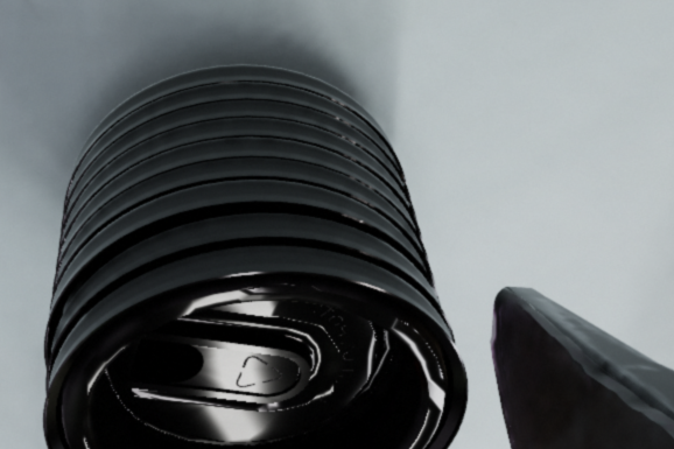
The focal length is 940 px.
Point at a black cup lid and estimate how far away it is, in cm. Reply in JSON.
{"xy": [325, 419], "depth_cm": 23.0}
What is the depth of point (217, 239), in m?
0.179
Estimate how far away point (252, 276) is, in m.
0.176
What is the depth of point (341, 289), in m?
0.178
